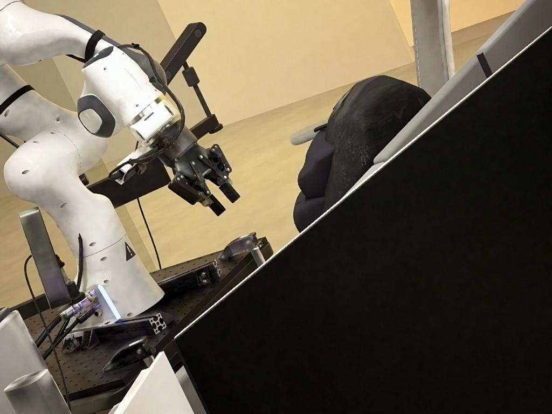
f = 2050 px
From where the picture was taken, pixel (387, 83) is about 3.0m away.
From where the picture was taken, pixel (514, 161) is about 2.1m away.
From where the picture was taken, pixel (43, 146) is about 3.8m away.
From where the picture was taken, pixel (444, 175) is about 2.0m away.
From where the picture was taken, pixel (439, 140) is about 2.0m away.
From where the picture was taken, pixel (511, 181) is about 2.1m away.
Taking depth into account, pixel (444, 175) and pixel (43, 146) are 1.9m apart.
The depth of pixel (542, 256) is 2.1m.
